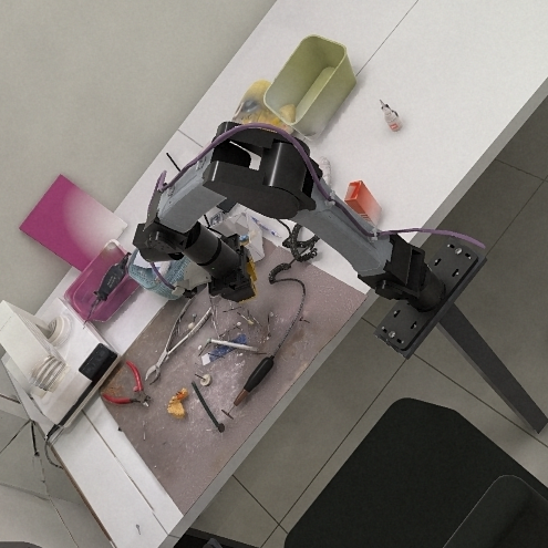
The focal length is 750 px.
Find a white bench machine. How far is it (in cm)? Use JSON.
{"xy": [74, 352], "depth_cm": 155.0}
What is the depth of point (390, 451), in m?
1.427
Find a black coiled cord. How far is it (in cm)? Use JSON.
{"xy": [293, 248], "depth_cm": 141.6}
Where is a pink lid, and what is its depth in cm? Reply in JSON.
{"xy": [89, 230], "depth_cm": 170.4}
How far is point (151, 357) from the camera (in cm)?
153.1
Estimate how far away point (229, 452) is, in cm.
133.8
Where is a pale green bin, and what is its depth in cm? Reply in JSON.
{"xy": [312, 61], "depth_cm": 157.9}
